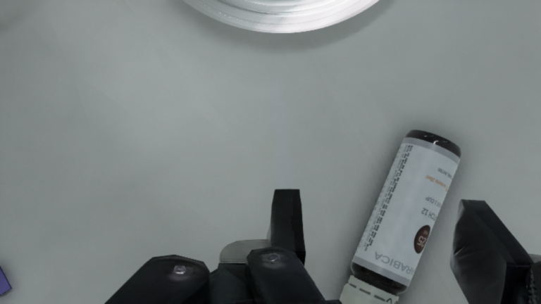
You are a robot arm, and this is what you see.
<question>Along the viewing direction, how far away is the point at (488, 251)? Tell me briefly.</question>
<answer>Maybe 14.2cm.</answer>
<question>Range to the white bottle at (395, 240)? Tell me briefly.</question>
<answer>22.9cm or so.</answer>
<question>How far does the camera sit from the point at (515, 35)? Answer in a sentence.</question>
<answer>I'd say 26.3cm.</answer>
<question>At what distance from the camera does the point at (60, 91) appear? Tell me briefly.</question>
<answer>About 25.9cm from the camera.</answer>
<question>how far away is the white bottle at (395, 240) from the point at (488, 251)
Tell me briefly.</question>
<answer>8.8cm</answer>
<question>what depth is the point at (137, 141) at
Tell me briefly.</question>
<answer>25.7cm from the camera.</answer>
